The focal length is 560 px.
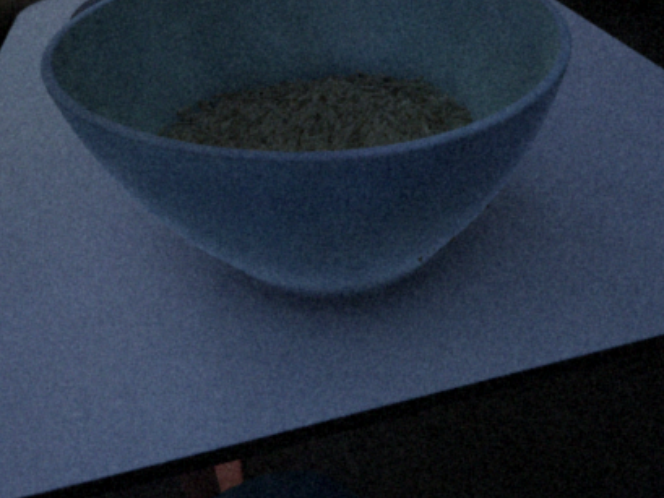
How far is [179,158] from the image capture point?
0.391 feet

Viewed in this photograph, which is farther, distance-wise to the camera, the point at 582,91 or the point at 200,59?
the point at 582,91

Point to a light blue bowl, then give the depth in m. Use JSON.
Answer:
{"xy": [453, 13], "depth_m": 0.213}

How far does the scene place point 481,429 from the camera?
2.666 feet

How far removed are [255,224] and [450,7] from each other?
0.136 m

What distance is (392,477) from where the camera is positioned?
2.544ft

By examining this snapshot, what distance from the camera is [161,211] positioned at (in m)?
0.145

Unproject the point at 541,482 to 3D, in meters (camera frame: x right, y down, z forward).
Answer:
(0.285, 0.317, 0.748)

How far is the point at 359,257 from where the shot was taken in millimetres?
145

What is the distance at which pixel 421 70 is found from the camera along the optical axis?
22.9 cm

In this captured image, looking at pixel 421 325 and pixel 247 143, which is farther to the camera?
pixel 247 143

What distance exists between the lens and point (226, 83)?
0.757 feet

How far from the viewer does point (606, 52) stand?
309 mm

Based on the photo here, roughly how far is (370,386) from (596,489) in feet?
2.376

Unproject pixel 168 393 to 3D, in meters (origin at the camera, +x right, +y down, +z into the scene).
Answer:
(-0.046, 0.041, 0.167)

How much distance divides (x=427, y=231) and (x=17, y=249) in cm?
16.1

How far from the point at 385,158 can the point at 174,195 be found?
5.0 cm

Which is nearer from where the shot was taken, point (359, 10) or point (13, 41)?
point (359, 10)
